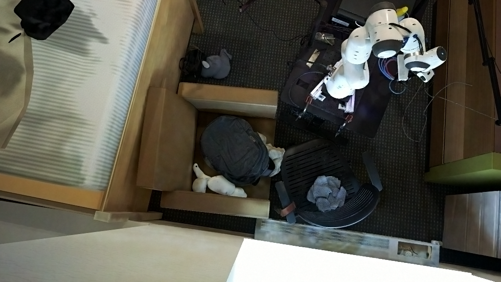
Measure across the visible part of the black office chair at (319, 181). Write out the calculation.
Physical size ≈ 60.4 cm
Opposite edges: (282, 178), (382, 188)
Apparent size = √((382 − 282)² + (188 − 178)²) = 100 px
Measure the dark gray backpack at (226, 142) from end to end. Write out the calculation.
Physical size ≈ 46.8 cm
Opposite edges: (208, 124), (260, 176)
Apparent size = √((260 − 208)² + (176 − 124)²) = 74 px
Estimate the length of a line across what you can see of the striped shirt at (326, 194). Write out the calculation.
Physical size ≈ 23.0 cm
Opposite edges: (316, 206), (339, 180)
Apparent size = √((339 − 316)² + (206 − 180)²) = 35 px
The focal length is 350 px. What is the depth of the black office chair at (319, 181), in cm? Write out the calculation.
Distance from the camera = focal length × physical size ÷ apparent size = 350 × 60.4 ÷ 100 = 211.4 cm
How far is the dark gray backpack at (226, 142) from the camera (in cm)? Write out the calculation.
Distance from the camera = focal length × physical size ÷ apparent size = 350 × 46.8 ÷ 74 = 221.4 cm
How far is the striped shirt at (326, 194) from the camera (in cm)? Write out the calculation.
Distance from the camera = focal length × physical size ÷ apparent size = 350 × 23.0 ÷ 35 = 230.0 cm
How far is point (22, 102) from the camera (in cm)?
159.2
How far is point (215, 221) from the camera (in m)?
2.63
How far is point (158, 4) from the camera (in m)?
1.94
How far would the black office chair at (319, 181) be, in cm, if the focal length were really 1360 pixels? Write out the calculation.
Distance from the camera = focal length × physical size ÷ apparent size = 1360 × 60.4 ÷ 100 = 821.4 cm
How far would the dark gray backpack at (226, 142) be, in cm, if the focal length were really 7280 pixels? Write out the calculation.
Distance from the camera = focal length × physical size ÷ apparent size = 7280 × 46.8 ÷ 74 = 4604.1 cm
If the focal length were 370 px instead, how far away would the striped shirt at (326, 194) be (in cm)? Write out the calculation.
Distance from the camera = focal length × physical size ÷ apparent size = 370 × 23.0 ÷ 35 = 243.1 cm
